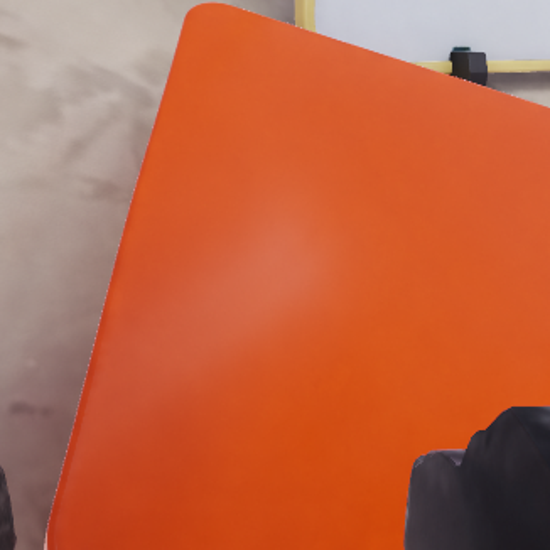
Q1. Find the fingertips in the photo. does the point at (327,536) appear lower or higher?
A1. Lower.

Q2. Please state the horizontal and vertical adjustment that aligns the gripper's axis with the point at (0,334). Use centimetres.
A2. Left: 9 centimeters, then down: 6 centimeters.

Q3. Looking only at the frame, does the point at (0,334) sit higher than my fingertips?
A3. Yep.

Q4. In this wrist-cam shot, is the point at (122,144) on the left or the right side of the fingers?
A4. Left.

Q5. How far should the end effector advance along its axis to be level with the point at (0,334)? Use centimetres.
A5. 13 centimeters.

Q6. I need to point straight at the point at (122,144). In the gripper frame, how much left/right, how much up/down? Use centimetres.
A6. Left: 6 centimeters, then down: 2 centimeters.

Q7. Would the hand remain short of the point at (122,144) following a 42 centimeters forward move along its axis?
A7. Nope.

